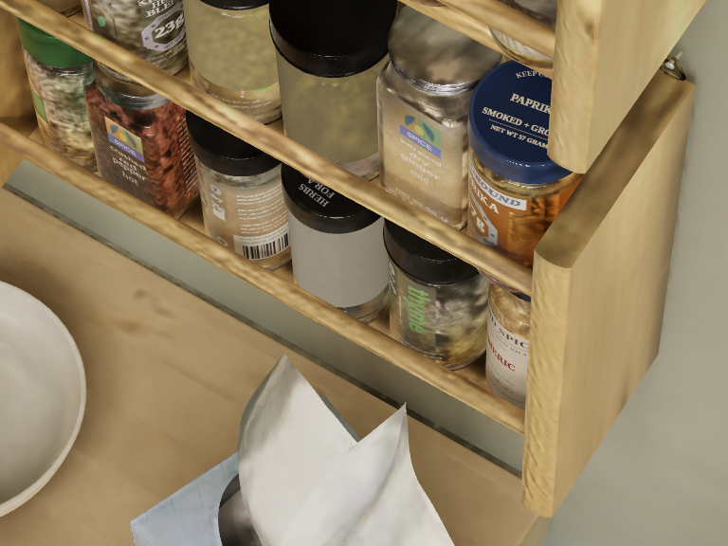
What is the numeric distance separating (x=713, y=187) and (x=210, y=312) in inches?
17.29

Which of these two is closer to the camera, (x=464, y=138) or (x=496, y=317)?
(x=464, y=138)

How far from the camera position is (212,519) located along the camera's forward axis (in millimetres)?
1383

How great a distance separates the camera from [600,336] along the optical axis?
1.22 meters

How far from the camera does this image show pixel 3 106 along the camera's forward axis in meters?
1.36

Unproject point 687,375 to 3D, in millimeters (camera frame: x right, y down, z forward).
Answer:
(148, 47, 1358)

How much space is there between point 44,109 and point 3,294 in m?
0.21

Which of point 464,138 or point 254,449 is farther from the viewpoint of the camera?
point 254,449

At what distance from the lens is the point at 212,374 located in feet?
5.15

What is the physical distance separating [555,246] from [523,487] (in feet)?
0.69

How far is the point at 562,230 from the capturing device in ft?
3.68

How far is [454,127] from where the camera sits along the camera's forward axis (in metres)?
1.15

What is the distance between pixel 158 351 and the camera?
5.177ft

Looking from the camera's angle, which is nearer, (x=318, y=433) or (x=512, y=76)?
(x=512, y=76)

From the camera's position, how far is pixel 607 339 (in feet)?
4.05

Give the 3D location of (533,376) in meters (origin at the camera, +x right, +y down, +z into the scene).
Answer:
(0.069, 0.042, 1.204)

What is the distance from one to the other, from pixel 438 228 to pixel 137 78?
14.4 cm

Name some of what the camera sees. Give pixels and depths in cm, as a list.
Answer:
- wooden spice shelf (617, 245): 116.6 cm
